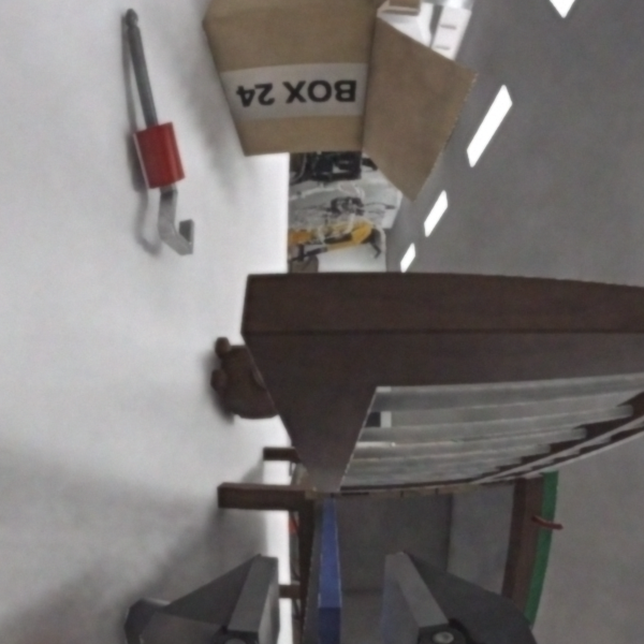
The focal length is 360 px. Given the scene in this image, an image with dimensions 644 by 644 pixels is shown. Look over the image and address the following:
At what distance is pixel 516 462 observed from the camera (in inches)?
4.87

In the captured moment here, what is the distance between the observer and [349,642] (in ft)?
0.767

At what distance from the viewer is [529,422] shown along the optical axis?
6.7cm

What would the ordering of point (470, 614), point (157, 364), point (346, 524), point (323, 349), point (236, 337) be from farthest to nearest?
point (346, 524)
point (236, 337)
point (157, 364)
point (470, 614)
point (323, 349)

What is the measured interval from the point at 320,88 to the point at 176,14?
0.383 feet

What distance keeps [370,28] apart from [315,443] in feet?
0.743

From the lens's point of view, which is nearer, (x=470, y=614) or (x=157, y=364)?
(x=470, y=614)

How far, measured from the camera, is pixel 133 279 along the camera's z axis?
0.386 ft

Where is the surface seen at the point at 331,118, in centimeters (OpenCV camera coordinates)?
(0.8, -15.6, 24.7)

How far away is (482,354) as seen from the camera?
0.030 m

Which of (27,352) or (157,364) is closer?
(27,352)

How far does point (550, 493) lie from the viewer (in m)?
0.182

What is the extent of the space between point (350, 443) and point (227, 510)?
198mm

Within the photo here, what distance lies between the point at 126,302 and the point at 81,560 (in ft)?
0.279

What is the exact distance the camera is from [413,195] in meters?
0.262

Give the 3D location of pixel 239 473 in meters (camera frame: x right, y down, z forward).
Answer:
(-0.064, 0.117, 0.258)

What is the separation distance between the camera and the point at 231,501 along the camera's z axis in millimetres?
196

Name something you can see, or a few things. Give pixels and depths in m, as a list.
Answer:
- hutch [338,332]: 0.027 m
- red grey hooked rod [151,151]: 0.109 m
- cardboard box [345,79]: 0.208 m
